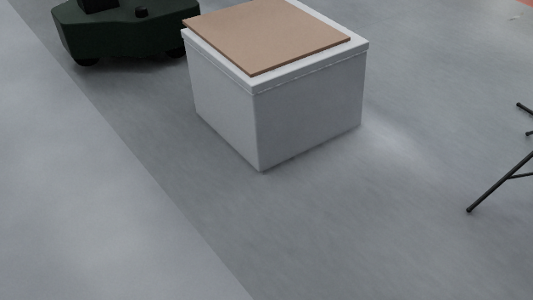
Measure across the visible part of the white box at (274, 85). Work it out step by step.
Actual size: about 85.1 cm
Edges: (196, 107), (366, 60)
Size in pixels = sqrt((366 - 196)^2 + (107 - 60)^2) = 176 px
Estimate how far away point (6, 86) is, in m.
2.764
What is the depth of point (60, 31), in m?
2.728
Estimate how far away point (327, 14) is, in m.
3.496
